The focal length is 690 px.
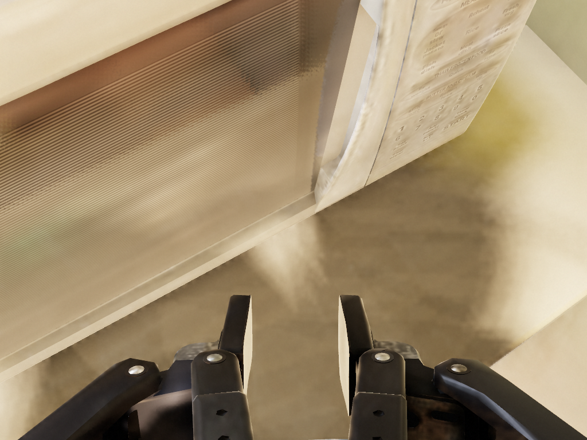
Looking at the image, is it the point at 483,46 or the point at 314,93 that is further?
the point at 483,46

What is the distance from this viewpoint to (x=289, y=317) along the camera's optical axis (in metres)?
0.484

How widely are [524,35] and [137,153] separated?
1.343 ft

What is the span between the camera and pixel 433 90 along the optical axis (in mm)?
403

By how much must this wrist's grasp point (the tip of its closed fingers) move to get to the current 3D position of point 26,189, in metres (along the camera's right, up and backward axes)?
(-0.110, 0.045, -0.056)

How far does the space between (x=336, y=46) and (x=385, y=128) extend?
108 millimetres

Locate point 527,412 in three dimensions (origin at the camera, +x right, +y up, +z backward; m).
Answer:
(0.052, -0.043, -0.153)

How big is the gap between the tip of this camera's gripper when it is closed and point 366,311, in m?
0.270

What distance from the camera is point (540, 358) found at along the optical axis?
0.914m

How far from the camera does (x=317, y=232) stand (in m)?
0.510

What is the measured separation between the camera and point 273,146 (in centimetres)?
36.1

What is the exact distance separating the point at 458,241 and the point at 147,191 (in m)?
0.264

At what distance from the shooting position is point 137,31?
0.239 meters

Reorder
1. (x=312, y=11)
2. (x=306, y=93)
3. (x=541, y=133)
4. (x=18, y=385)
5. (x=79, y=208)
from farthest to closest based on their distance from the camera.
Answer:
(x=541, y=133) > (x=18, y=385) > (x=306, y=93) > (x=79, y=208) > (x=312, y=11)

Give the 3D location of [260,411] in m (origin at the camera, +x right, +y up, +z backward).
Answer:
(-0.022, -0.128, -0.459)

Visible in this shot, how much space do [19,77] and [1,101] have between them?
0.039 feet

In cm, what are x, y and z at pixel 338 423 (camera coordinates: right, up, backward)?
(3.0, -13.5, -45.6)

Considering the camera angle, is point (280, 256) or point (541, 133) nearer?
point (280, 256)

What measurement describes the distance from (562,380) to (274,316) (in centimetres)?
56.5

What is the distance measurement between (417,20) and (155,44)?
0.136 metres

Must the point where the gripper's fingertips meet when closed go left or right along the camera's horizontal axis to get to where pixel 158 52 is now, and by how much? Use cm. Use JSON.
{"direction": "left", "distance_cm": 5.2}

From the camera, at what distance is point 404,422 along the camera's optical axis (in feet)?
0.477

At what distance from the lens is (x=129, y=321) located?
1.582ft

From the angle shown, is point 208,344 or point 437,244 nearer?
point 208,344

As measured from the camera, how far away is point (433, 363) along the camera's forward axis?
0.472m

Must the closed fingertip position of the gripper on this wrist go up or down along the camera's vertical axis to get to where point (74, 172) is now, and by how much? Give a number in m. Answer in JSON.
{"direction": "up", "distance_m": 0.052}

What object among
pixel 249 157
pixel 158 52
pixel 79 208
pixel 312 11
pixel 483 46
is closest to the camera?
pixel 158 52
